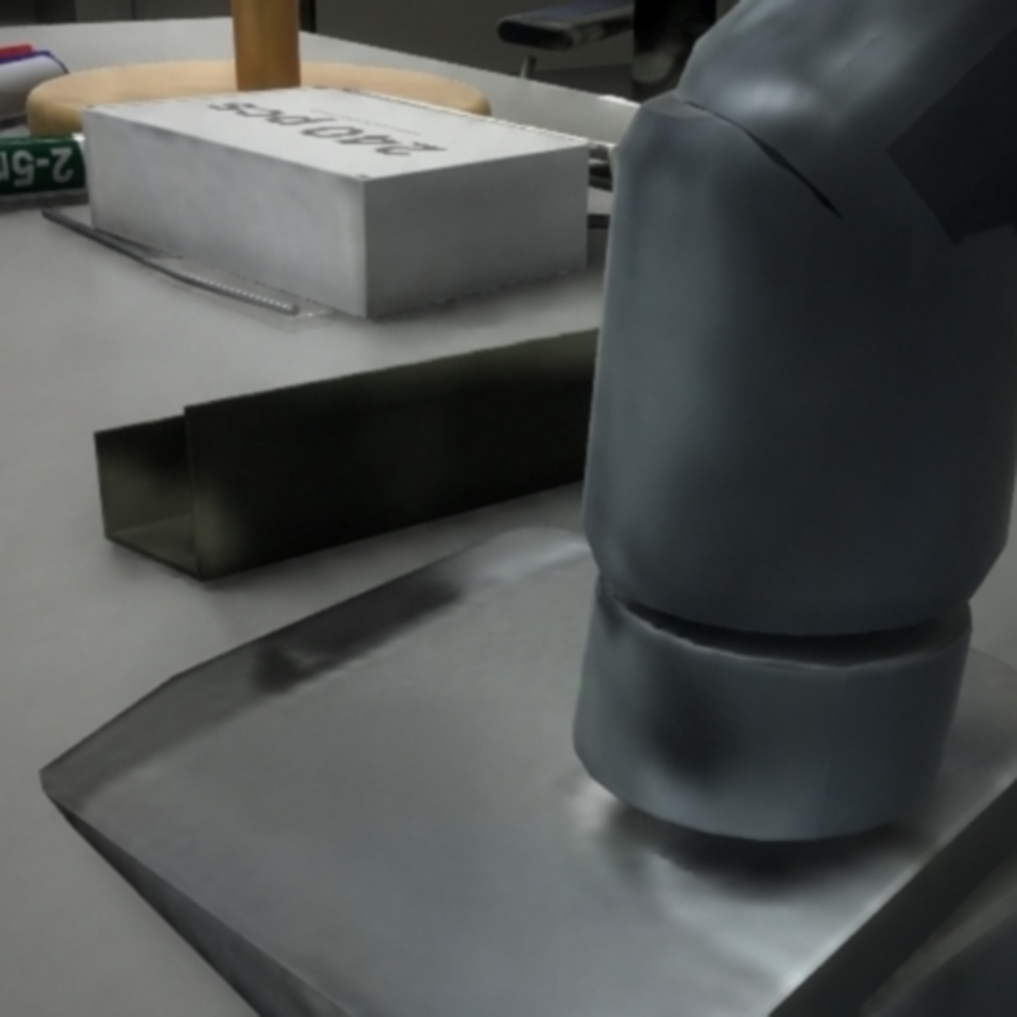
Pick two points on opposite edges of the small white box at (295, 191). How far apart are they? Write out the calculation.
Real size ≈ 13.7 cm
Opposite edges: (84, 151), (586, 247)
Apparent size = √((586 − 84)² + (247 − 151)²) = 511 px
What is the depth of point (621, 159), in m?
0.14
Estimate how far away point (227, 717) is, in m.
0.19
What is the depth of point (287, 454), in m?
0.23
